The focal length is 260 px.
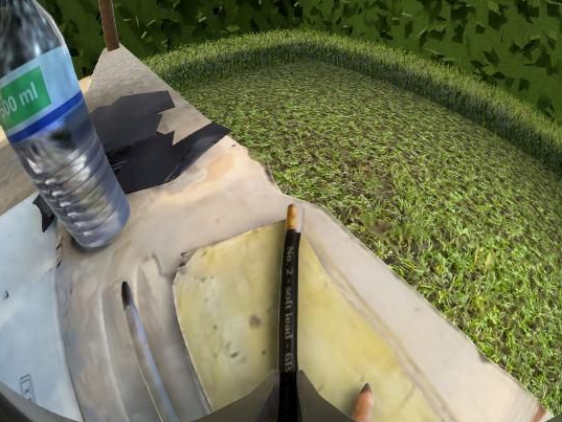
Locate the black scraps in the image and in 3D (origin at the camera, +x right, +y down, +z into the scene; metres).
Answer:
(155, 150), at (-0.133, -0.062, 0.243)

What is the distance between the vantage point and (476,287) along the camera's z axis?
858 millimetres

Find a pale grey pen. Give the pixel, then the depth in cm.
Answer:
(129, 317), 12.2 cm

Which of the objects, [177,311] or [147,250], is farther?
[147,250]

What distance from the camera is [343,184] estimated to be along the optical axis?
1.37 meters

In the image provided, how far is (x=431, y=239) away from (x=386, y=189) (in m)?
0.40

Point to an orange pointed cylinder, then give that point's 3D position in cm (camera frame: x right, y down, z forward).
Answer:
[367, 404], at (3.6, 8.5, 8.6)

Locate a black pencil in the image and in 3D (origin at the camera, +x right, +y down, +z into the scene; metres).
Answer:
[286, 374], at (0.001, 0.072, 0.098)

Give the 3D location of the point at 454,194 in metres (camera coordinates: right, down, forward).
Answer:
(1.024, -0.089, 1.272)

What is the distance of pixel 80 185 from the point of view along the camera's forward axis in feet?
0.43

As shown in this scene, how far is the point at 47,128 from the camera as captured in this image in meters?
0.10

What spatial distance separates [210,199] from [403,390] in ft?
0.61

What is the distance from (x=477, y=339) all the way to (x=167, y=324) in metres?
1.09

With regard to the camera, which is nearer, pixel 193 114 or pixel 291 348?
pixel 291 348

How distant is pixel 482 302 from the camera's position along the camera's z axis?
80.5 cm

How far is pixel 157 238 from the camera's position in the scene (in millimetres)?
177

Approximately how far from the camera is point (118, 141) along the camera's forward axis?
208 mm

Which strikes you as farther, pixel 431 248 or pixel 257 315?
pixel 431 248

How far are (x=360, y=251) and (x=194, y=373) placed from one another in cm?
12.7

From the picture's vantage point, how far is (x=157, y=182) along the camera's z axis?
21.4 centimetres

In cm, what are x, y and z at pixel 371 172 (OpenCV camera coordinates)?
(53.1, -22.7, 143.8)
